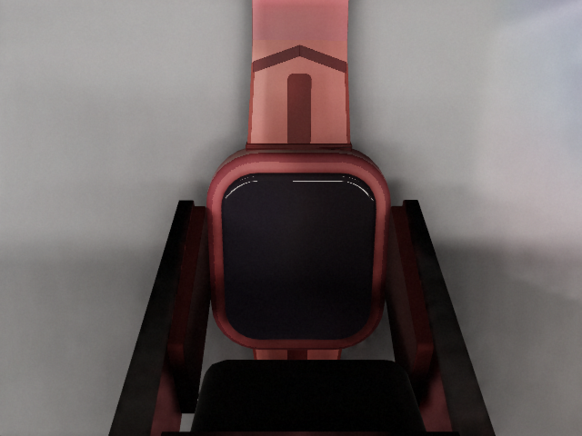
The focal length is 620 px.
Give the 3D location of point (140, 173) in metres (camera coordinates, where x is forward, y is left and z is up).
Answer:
(0.158, 0.038, 0.011)

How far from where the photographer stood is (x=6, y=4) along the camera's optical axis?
0.470 feet

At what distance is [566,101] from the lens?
151 mm

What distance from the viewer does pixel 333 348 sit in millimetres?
159

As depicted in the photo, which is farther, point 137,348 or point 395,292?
point 395,292

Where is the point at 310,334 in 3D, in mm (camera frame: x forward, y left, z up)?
(156, -5, -30)

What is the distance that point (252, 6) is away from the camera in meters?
0.137

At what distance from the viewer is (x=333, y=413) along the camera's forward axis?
0.061m

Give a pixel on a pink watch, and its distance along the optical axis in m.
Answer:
[316,304], 0.153 m

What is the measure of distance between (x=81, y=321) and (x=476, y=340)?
0.112 m

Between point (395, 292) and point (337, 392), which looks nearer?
point (337, 392)

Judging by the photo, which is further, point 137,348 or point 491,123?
point 491,123

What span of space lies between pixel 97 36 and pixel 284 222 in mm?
62

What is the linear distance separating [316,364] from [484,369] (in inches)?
4.91

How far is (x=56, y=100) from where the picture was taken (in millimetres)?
151

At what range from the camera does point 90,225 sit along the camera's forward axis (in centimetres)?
16.3

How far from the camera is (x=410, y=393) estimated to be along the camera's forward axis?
66 millimetres

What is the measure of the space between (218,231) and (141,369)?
45 millimetres
